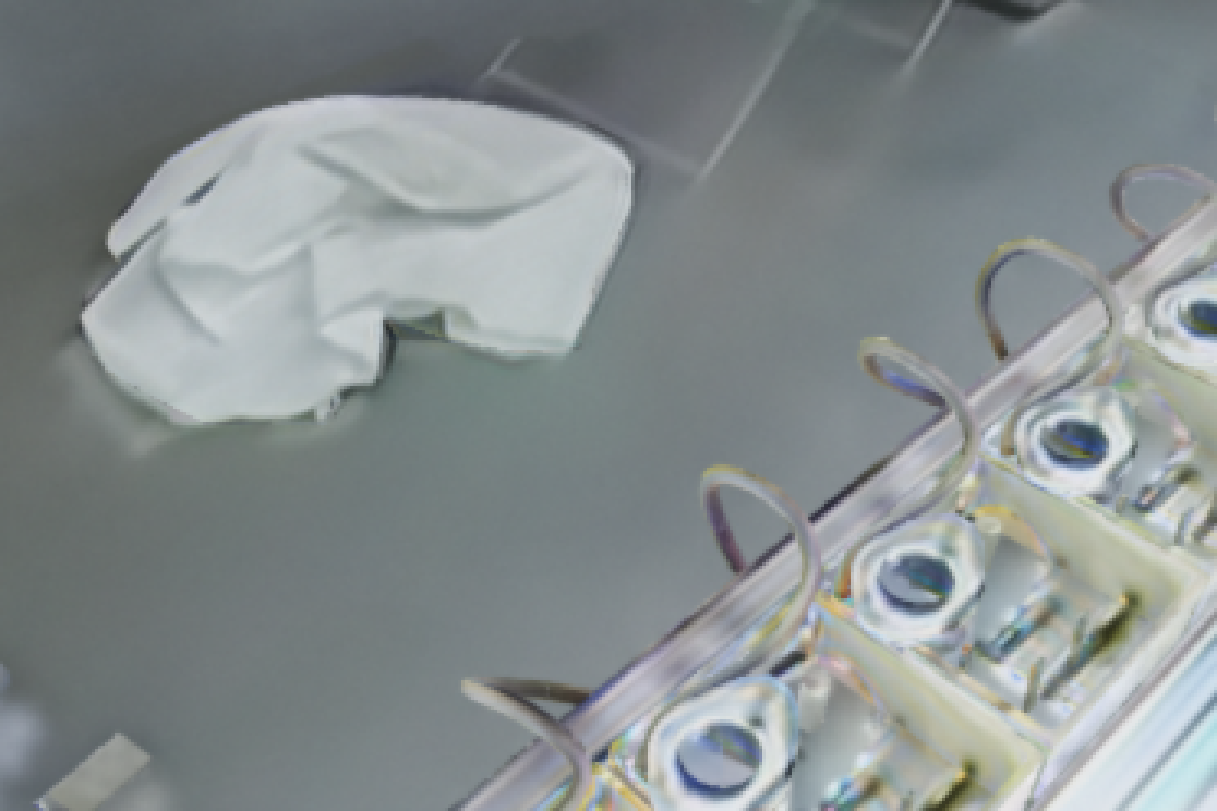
**Would a ruler show the white cloth as wider than 10 cm? (yes/no)**
yes

**distance from camera to the white cloth (cm)? Tell me briefly.**
52.4 cm or so.

